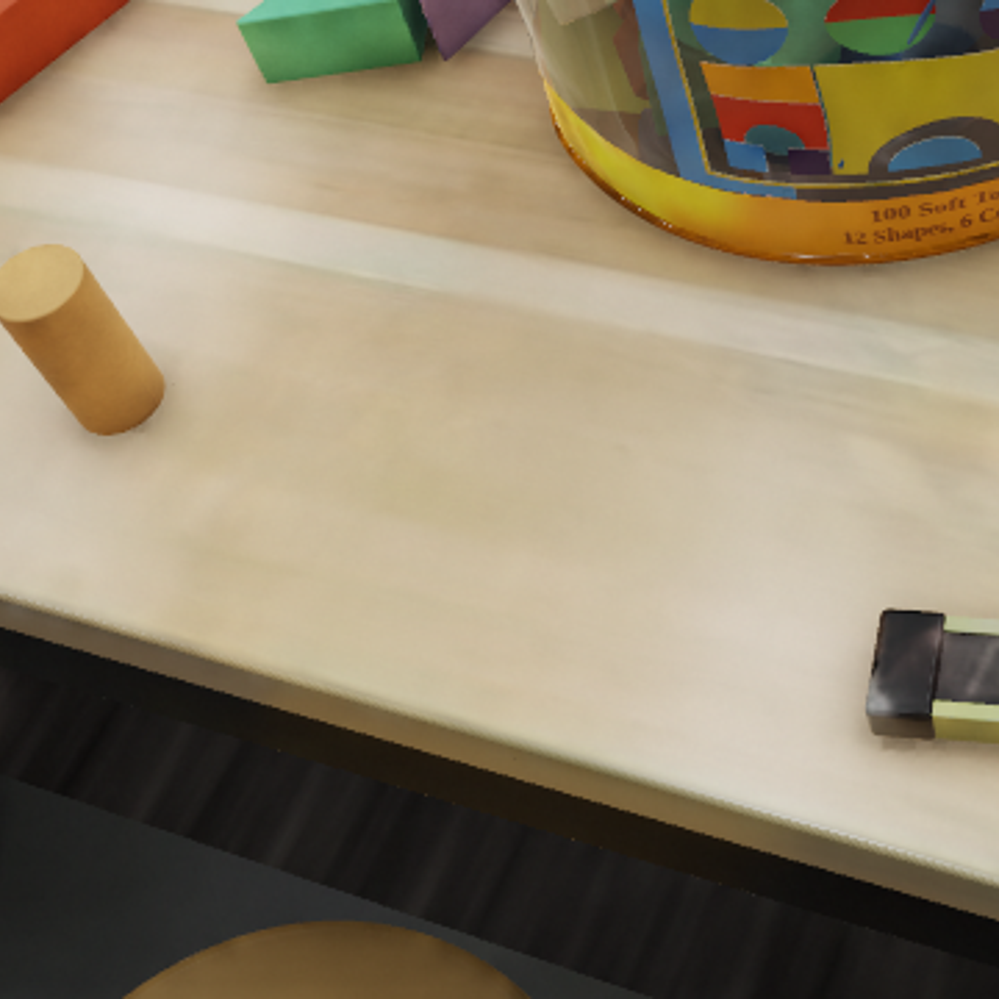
The orange cylinder width? I need it in meters. Just the number.
0.036
How long is the orange cylinder, as best you can tell? I need it in meters. Just the number.
0.083
